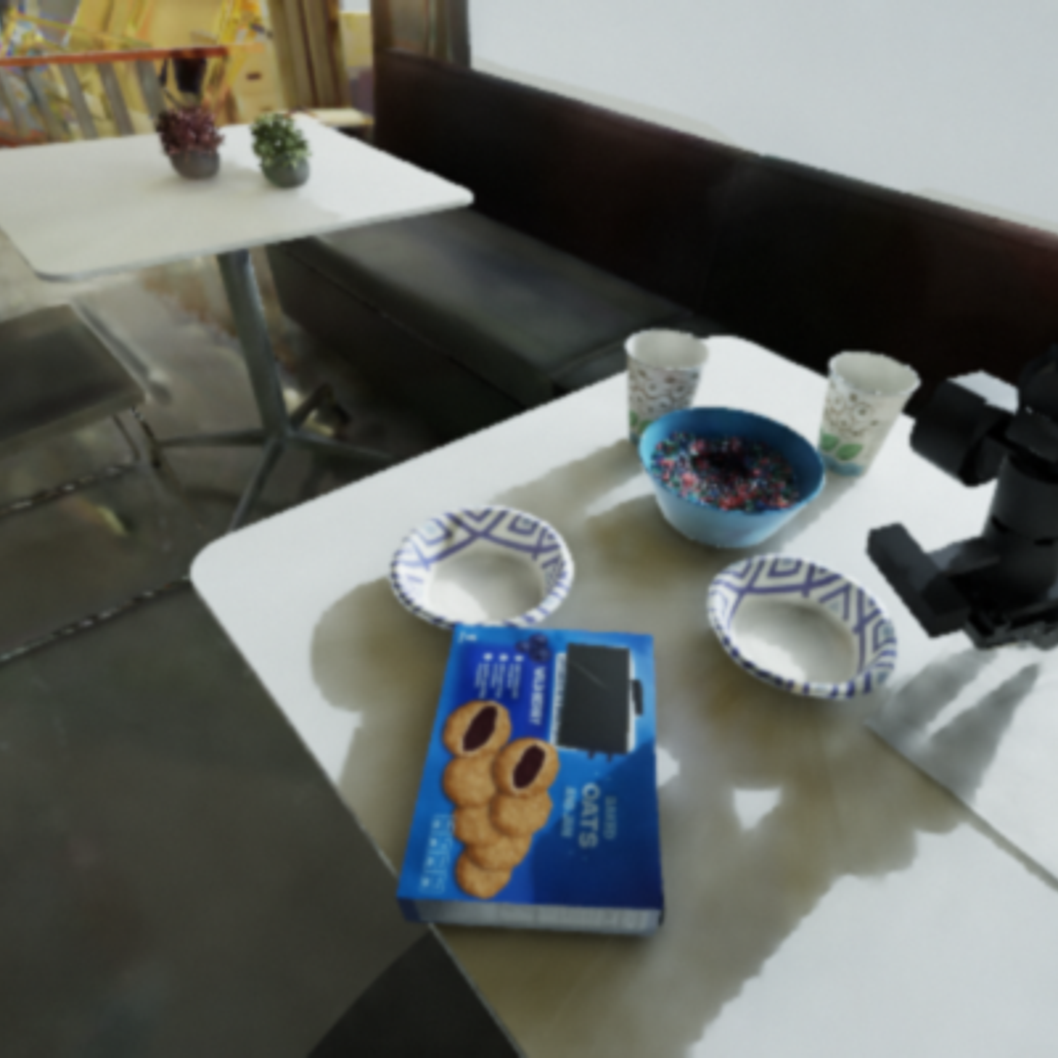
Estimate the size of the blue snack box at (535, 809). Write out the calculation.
Physical span ≈ 19.5 cm
Edges: (529, 927), (546, 630)
Span in the image = sqrt((546 - 529)^2 + (927 - 630)^2) = 297 px
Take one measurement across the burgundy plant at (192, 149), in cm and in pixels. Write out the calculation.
Physical span ≈ 15.3 cm
Edges: (184, 106), (198, 179)
Span in the image = sqrt((198 - 184)^2 + (179 - 106)^2) = 74 px
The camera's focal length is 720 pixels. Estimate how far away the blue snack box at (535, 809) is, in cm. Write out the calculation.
Depth = focal length * physical span / span in the image = 720 * 19.5 / 297 = 47.3 cm
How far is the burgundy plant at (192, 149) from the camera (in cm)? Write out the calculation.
Depth = focal length * physical span / span in the image = 720 * 15.3 / 74 = 148.9 cm
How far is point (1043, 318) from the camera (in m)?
1.20
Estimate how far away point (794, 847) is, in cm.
46.6
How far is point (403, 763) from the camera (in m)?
0.49
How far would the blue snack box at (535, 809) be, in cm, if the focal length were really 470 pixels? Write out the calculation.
Depth = focal length * physical span / span in the image = 470 * 19.5 / 297 = 30.9 cm
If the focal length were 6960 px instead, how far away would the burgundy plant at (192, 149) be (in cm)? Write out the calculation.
Depth = focal length * physical span / span in the image = 6960 * 15.3 / 74 = 1439.0 cm
